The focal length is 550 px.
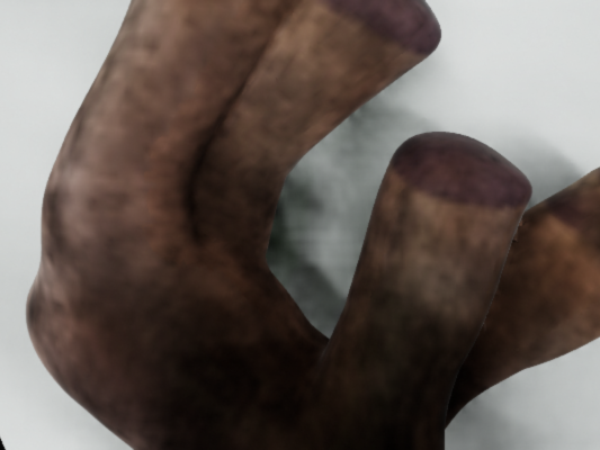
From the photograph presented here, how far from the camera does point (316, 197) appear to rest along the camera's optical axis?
0.171m

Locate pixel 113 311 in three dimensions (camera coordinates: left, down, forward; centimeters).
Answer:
(3.7, 1.7, 11.0)

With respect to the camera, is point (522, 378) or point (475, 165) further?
point (522, 378)

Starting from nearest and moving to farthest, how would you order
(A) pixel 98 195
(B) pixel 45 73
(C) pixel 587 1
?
1. (A) pixel 98 195
2. (C) pixel 587 1
3. (B) pixel 45 73

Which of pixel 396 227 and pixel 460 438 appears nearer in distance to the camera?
pixel 396 227

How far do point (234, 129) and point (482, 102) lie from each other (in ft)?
0.257

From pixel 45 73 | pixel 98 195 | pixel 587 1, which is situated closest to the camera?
pixel 98 195

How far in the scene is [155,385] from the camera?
0.111 metres

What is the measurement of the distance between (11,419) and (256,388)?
0.138 metres

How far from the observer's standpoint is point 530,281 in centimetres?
11.7

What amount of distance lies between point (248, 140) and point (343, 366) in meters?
0.051

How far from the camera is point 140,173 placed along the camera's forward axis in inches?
4.25

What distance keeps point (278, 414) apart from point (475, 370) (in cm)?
4.4

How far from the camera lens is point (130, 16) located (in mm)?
100

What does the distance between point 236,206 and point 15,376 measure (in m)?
0.131

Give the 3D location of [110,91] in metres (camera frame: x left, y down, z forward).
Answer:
(0.035, -0.024, 0.101)

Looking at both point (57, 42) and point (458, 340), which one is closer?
point (458, 340)

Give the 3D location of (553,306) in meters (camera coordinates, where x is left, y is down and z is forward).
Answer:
(-0.052, 0.017, 0.115)

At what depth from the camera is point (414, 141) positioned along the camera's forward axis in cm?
12.1

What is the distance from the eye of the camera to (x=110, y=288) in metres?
0.109

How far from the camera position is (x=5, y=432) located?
20.8 cm

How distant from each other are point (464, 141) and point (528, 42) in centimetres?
5.4

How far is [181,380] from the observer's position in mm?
112
